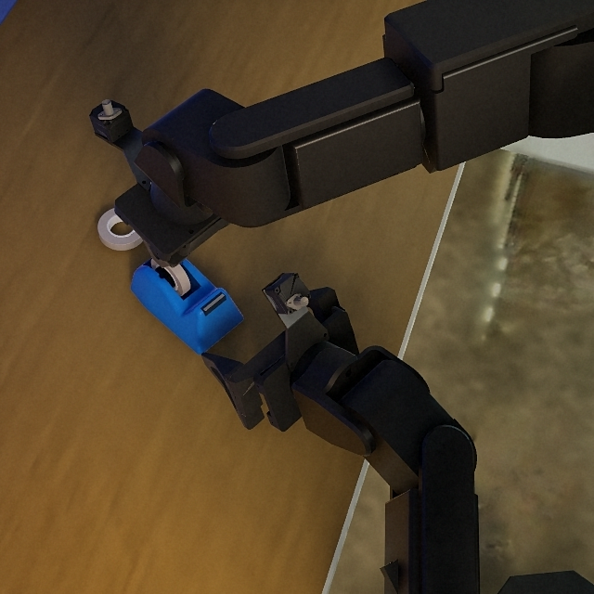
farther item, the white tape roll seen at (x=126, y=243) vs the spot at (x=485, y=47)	The white tape roll seen at (x=126, y=243)
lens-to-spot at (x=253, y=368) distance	91.4 centimetres
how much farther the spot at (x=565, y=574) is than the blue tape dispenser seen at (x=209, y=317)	45.8 centimetres
